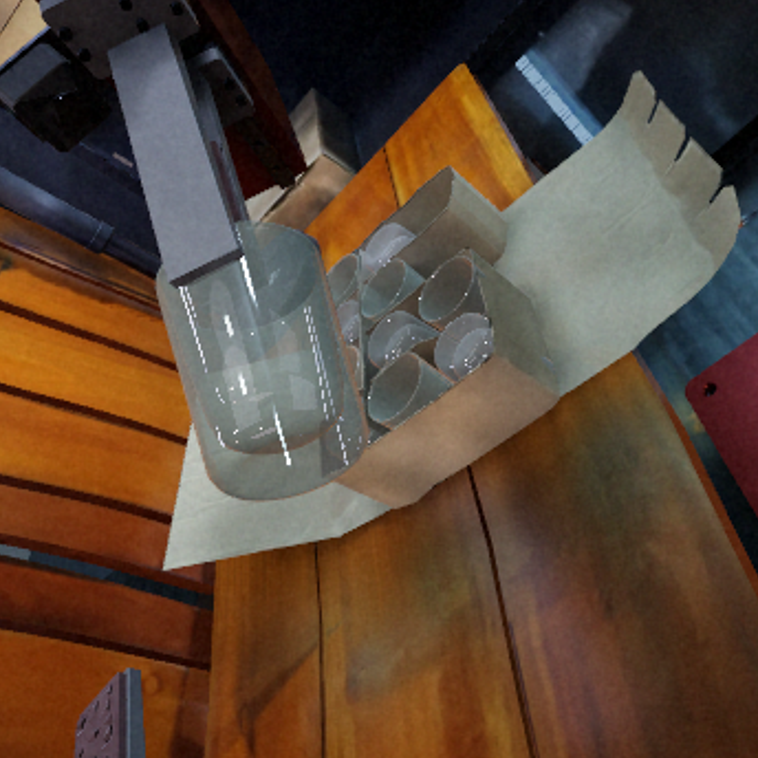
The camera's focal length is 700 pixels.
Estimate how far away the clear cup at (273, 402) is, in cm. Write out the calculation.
True size ≈ 6.6 cm
Edge pixels: (234, 260), (300, 495)
Size in the image = √((300 − 234)² + (495 − 260)²) = 244 px
Distance from the camera = focal length × true size / size in the image = 700 × 6.6 / 244 = 18.9 cm
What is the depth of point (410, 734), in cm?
39.5
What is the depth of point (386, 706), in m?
0.417
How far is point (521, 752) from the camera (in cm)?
34.4
